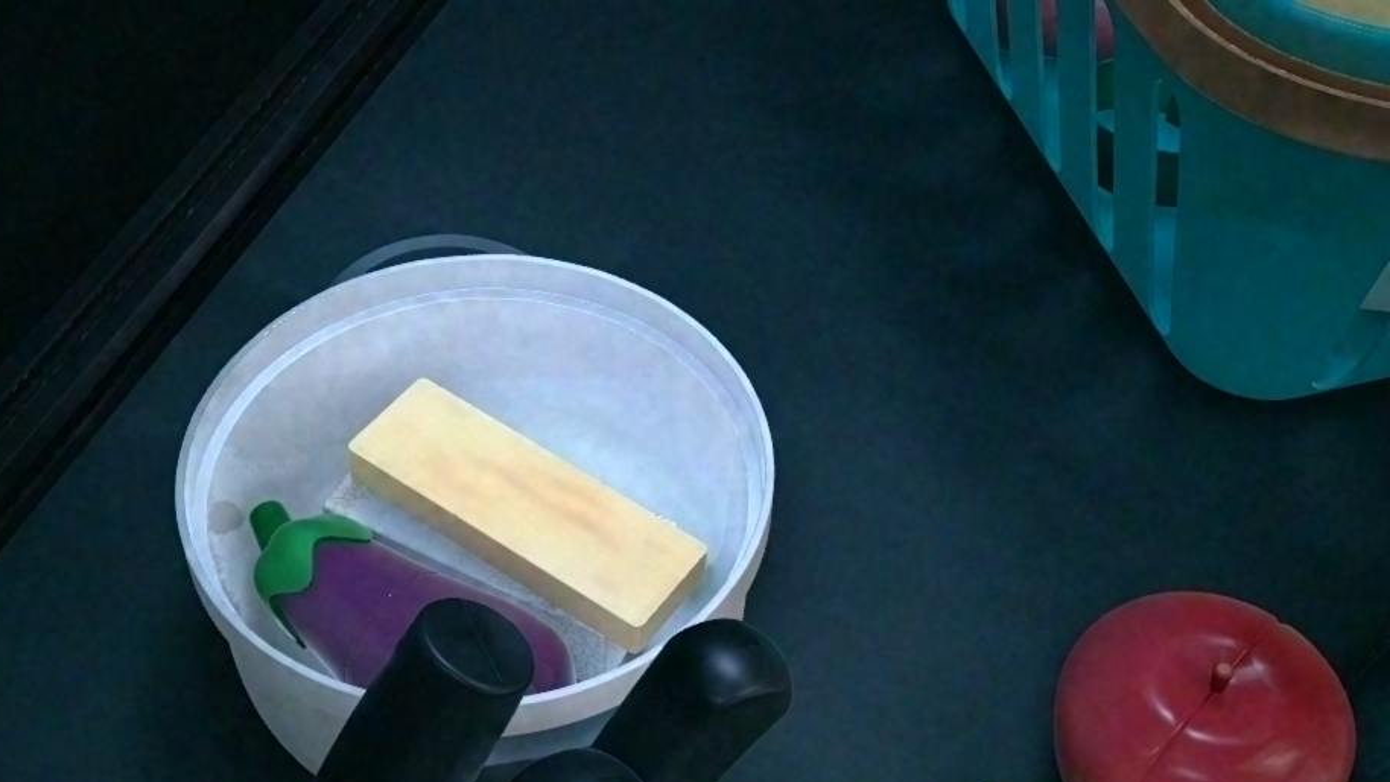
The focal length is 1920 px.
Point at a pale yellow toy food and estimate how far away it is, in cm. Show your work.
Pixel: (548, 522)
Edges: (377, 417), (679, 606)
Span in the image = sqrt((679 - 377)^2 + (606 - 417)^2) = 356 px
Physical span ≈ 7.7 cm
Depth = focal length * physical span / span in the image = 1920 * 7.7 / 356 = 41.5 cm
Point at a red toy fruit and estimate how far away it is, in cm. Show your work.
Pixel: (1194, 750)
Edges: (1054, 733), (1356, 733)
Span in the image = 1356 - 1054 = 302 px
Physical span ≈ 5.5 cm
Depth = focal length * physical span / span in the image = 1920 * 5.5 / 302 = 35.0 cm
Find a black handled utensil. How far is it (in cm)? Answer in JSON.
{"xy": [390, 769], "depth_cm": 20.5}
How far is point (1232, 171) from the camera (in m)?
0.395
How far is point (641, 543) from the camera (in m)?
0.388
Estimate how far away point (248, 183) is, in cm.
49.0
